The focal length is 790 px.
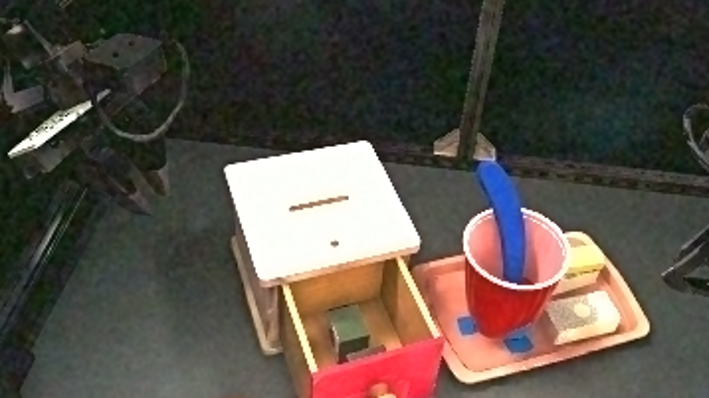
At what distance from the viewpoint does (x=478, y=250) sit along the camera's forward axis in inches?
30.79

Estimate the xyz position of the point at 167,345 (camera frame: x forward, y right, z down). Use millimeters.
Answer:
(770, -173, 135)

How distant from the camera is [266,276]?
689 millimetres

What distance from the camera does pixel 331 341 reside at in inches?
29.39

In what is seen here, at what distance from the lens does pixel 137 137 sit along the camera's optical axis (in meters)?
0.593

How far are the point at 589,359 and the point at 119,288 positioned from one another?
0.468m

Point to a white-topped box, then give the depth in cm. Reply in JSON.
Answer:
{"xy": [319, 250], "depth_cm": 71.3}

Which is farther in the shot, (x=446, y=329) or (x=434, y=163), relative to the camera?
(x=434, y=163)

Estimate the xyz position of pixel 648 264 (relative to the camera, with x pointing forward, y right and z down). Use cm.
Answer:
(87.2, 32.9, 7.2)

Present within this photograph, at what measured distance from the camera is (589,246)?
836mm

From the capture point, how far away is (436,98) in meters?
0.922

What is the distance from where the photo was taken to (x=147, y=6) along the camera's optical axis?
2.877 ft

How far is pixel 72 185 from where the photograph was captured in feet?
2.930

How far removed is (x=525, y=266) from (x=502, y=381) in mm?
115

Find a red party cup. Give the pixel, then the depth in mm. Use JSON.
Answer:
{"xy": [549, 248], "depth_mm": 760}

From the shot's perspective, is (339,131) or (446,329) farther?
(339,131)

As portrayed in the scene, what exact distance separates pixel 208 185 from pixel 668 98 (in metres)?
0.540

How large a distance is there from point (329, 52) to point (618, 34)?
1.060ft
